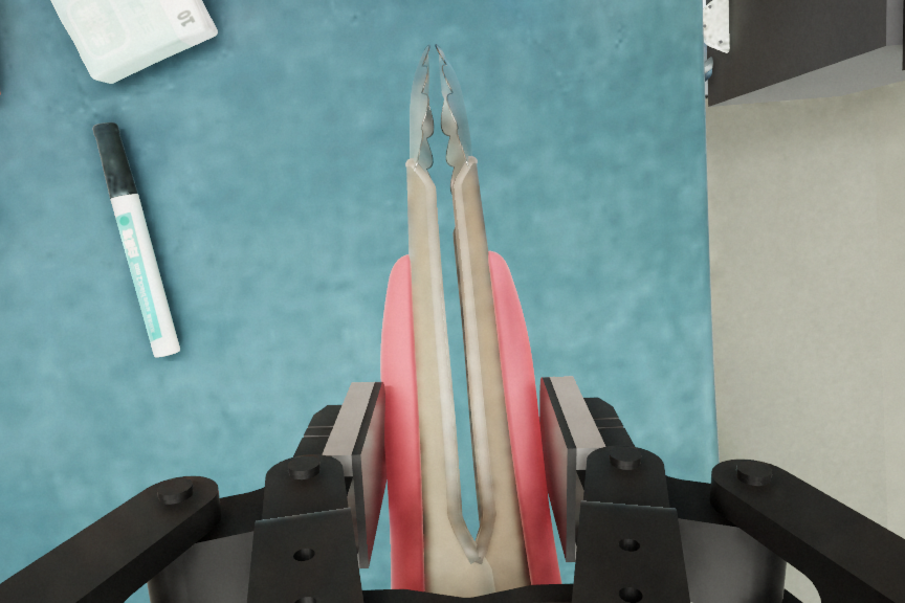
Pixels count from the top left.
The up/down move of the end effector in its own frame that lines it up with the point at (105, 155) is 0.04 m up.
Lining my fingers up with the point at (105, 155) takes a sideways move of 0.21 m to the left.
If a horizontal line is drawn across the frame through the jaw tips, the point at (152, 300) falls above it.
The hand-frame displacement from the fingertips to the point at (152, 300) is 0.19 m to the left, 0.05 m down and 0.29 m forward.
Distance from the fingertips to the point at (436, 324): 0.03 m.
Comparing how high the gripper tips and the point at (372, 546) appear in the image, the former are higher.
